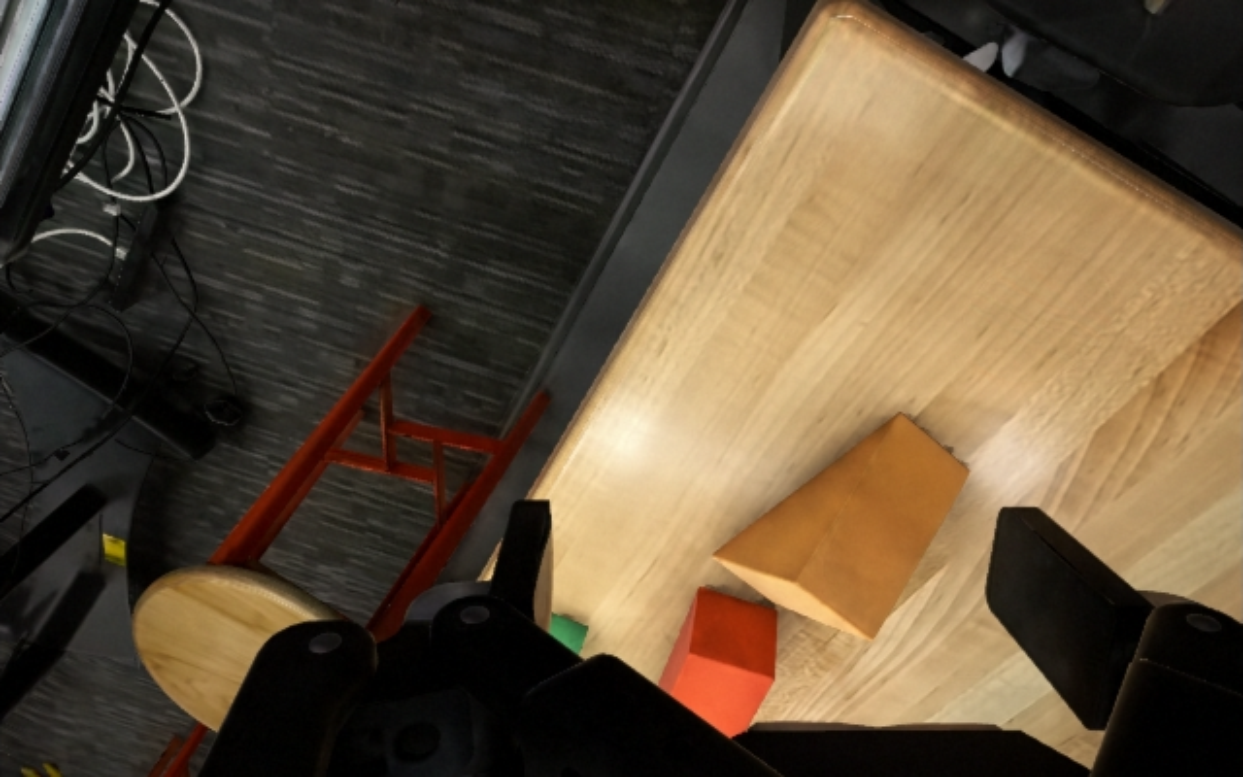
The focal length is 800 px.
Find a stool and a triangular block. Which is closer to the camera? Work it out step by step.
Stool: at (183, 645), depth ~ 98.8 cm
Triangular block: at (843, 539), depth ~ 27.6 cm
Depths: 27.6 < 98.8
Closer to the camera: triangular block
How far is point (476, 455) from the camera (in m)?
1.60
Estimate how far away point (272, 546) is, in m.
1.86
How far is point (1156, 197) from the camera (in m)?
0.23
